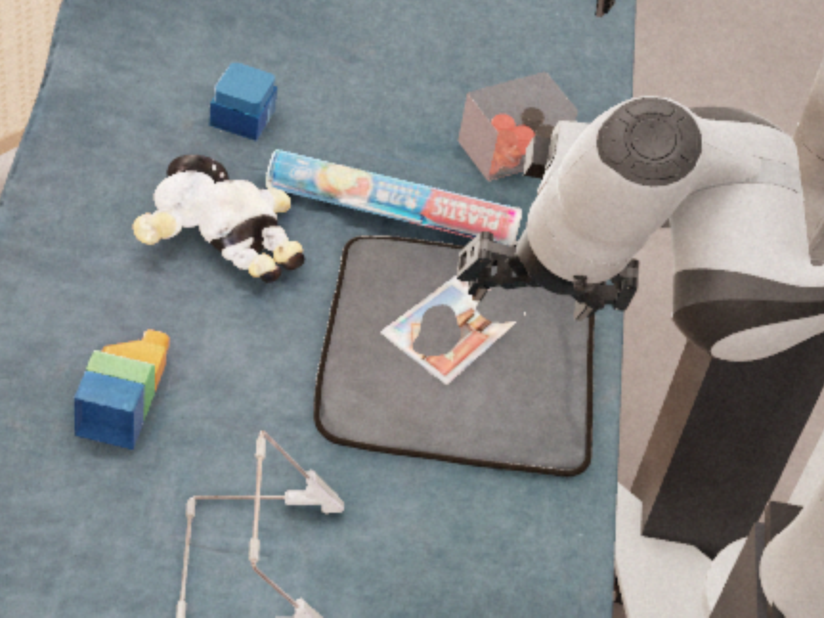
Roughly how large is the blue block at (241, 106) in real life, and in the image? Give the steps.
Physical size ≈ 8.2 cm
Endpoints: (233, 133), (254, 68)
Apparent size = √((254 − 233)² + (133 − 68)²) = 68 px
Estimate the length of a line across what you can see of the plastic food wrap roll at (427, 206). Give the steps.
Physical size ≈ 29.3 cm
Endpoints: (268, 167), (517, 228)
Apparent size = √((517 − 268)² + (228 − 167)²) = 256 px
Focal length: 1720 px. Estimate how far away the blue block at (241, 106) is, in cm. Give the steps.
Distance = focal length × physical size / apparent size = 1720 × 8.2 / 68 = 207.4 cm
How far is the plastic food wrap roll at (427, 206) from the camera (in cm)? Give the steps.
Distance = focal length × physical size / apparent size = 1720 × 29.3 / 256 = 196.9 cm
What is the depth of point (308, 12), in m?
2.234
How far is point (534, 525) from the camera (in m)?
1.709
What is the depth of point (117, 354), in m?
1.790
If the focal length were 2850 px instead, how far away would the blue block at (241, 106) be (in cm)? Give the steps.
Distance = focal length × physical size / apparent size = 2850 × 8.2 / 68 = 343.7 cm
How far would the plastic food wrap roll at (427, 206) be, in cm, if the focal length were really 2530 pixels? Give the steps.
Distance = focal length × physical size / apparent size = 2530 × 29.3 / 256 = 289.6 cm
